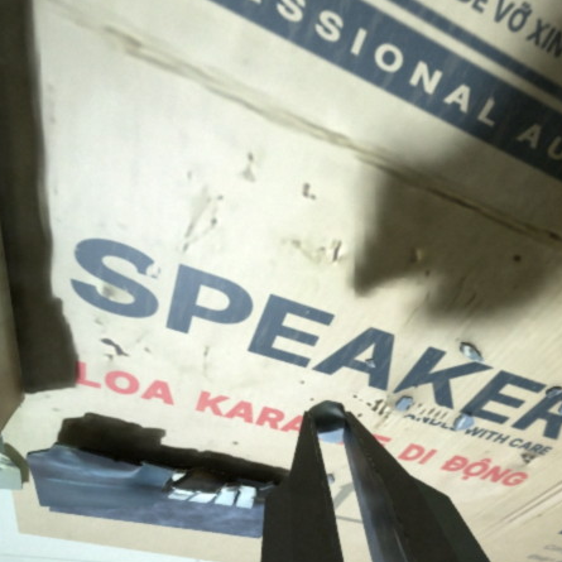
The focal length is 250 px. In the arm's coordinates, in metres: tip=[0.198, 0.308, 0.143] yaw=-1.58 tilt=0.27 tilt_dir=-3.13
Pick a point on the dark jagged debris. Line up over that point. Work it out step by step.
Dark jagged debris: pixel (99, 474)
Going straight down, the gripper lands at: (304, 298)
Offset right in the picture ≈ -0.152 m
Offset up in the picture ≈ -0.137 m
Picture right, in the arm's axes = (cos(yaw), sin(yaw)) = (cos(-1.58), sin(-1.58)) = (-0.009, -1.000)
Picture up, in the arm's axes = (-sin(yaw), cos(yaw)) = (1.000, -0.009)
Move = offset right × picture right + offset up × picture up = -0.152 × (-0.009, -1.000) + (-0.137) × (1.000, -0.009) = (-0.136, 0.153) m
Goal = tip + move = (0.198, 0.308) + (-0.136, 0.153) = (0.062, 0.461) m
Length of the move = √((-0.136)² + 0.153²) = 0.205 m
Lined up to begin with (within 0.02 m)? 0.205 ≥ 0.02, so no
